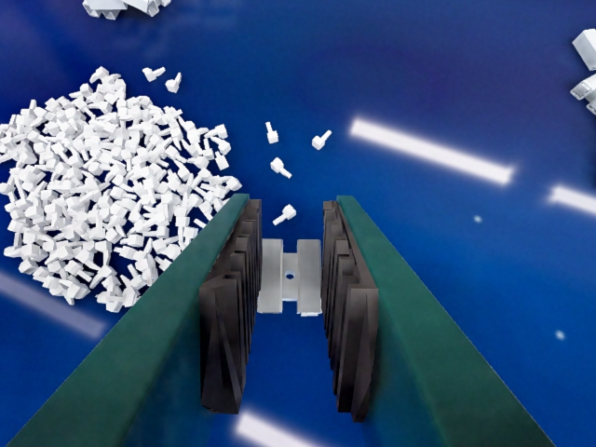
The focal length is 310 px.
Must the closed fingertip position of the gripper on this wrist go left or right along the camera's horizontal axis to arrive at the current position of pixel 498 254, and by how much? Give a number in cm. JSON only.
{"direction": "right", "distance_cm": 8.9}

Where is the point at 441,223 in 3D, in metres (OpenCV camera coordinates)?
(0.065, 0.000, 0.143)

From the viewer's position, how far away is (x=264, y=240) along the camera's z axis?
87 millimetres

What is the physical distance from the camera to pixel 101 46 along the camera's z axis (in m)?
0.175

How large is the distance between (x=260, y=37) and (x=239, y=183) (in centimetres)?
9.7

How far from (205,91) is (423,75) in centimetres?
11.9

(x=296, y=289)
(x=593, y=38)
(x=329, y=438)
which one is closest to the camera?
(x=296, y=289)

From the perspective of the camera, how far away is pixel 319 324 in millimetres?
127

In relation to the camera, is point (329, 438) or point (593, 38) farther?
point (593, 38)

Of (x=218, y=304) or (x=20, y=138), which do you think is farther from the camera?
(x=20, y=138)

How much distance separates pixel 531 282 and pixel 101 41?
25.6 cm

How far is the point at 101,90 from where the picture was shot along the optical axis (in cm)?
15.7

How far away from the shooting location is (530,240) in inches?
5.57

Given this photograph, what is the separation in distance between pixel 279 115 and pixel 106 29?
124 millimetres

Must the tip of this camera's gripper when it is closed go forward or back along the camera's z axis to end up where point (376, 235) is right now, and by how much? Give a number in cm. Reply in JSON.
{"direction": "back", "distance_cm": 2.7}

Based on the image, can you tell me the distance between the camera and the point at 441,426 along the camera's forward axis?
0.92 inches

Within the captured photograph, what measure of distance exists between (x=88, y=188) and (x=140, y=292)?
55 mm

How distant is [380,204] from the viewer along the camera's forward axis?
14.5 centimetres

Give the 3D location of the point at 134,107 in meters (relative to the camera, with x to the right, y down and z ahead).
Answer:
(-0.083, -0.058, 0.150)

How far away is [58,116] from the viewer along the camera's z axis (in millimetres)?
152

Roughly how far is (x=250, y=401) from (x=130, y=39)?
205 mm

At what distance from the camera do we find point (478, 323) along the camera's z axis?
12.9 cm

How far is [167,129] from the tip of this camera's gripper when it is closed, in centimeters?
10.9

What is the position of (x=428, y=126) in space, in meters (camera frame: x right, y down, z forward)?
(0.066, -0.050, 0.160)

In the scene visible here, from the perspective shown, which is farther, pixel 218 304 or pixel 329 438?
pixel 329 438

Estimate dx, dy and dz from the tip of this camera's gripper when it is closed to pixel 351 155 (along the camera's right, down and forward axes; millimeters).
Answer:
(28, -38, 70)

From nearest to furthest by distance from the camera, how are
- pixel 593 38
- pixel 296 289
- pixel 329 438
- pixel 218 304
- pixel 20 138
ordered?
pixel 218 304, pixel 296 289, pixel 329 438, pixel 20 138, pixel 593 38
